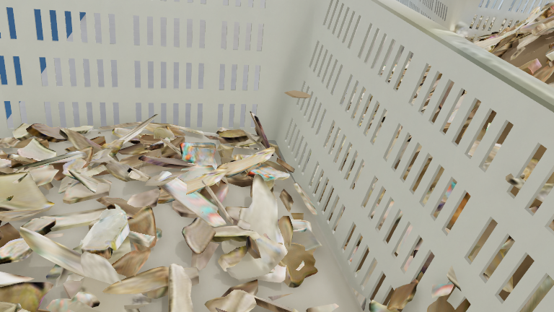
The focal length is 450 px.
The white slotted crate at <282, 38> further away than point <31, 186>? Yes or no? yes
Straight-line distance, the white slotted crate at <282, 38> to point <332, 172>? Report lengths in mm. The distance is about 162 millimeters.
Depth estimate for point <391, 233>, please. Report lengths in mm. I'd estimate 324 millimeters.
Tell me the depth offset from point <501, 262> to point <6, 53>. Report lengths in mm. Something like 186 millimeters.
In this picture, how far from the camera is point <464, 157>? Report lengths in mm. It's roughly 231 millimeters from the lens.
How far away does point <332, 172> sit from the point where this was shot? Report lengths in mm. Roughly 363 millimeters from the viewpoint.
